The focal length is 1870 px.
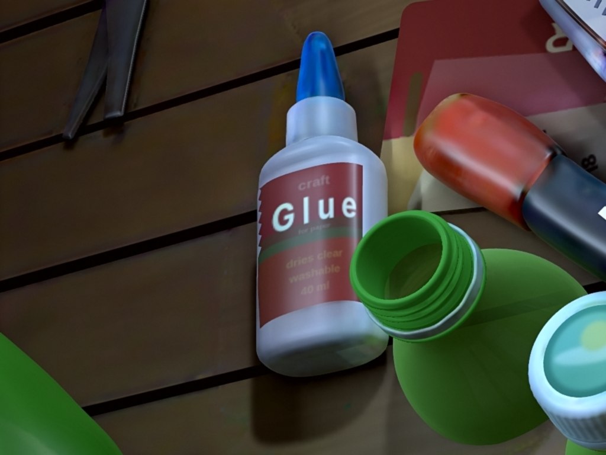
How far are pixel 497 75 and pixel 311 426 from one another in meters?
0.112

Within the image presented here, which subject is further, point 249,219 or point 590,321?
point 249,219

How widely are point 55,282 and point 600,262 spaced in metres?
0.188

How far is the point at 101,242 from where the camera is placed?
57.3 centimetres

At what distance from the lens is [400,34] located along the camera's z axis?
0.550 meters

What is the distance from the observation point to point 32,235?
590 mm

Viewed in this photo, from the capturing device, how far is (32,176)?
60.2 centimetres

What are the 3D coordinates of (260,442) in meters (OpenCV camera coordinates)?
(-0.012, 0.058, 0.508)

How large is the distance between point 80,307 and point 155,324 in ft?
0.101

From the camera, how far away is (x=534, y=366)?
0.403m

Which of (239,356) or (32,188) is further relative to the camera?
(32,188)

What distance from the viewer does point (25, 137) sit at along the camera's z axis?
24.13 inches

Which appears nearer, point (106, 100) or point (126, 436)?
point (126, 436)

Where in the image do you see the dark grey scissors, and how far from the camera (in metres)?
(121, 48), 0.603 metres

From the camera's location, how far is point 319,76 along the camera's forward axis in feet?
1.749

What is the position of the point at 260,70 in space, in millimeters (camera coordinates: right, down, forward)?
(-13, -48, 574)

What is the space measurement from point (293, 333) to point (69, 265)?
11.2 cm

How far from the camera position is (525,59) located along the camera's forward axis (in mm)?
522
